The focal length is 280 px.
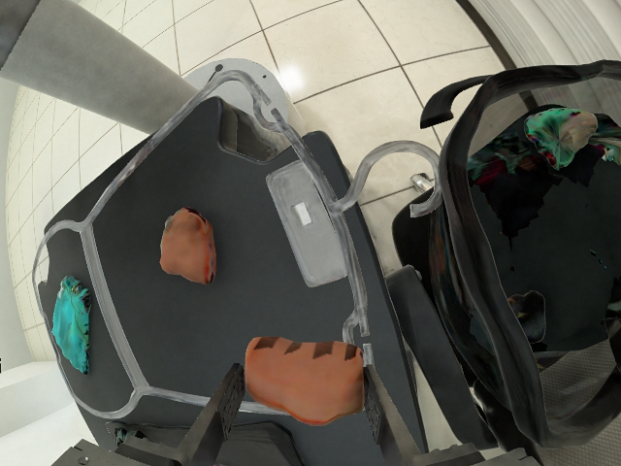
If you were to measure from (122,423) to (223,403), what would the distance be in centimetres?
43.4

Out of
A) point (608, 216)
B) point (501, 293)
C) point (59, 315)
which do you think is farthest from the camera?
point (59, 315)

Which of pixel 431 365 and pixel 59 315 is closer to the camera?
pixel 431 365

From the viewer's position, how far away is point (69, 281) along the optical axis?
33.6cm

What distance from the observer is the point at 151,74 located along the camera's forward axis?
407mm

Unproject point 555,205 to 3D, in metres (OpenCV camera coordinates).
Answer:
(0.311, -0.035, 0.254)

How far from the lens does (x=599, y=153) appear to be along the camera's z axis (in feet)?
0.746

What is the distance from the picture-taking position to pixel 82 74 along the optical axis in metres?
0.278

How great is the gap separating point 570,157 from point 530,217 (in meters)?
0.104

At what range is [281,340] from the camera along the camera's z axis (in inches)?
6.22

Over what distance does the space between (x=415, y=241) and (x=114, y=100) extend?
0.592 meters

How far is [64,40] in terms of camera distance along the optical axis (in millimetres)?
212

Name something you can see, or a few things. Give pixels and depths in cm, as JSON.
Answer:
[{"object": "black mesh tote bag", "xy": [553, 399], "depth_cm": 18.4}, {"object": "turquoise folded garment", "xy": [75, 318], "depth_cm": 32.0}, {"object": "clear plastic hanger", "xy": [313, 244], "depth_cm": 25.1}, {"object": "orange-brown folded garment", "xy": [314, 380], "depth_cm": 13.2}]

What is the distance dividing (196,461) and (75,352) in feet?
1.494

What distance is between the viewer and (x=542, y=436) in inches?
3.90

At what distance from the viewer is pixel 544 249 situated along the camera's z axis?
0.264 metres

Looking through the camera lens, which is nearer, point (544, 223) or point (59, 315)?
point (544, 223)

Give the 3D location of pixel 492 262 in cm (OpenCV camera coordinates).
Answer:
(10.9, 1.8, 14.0)
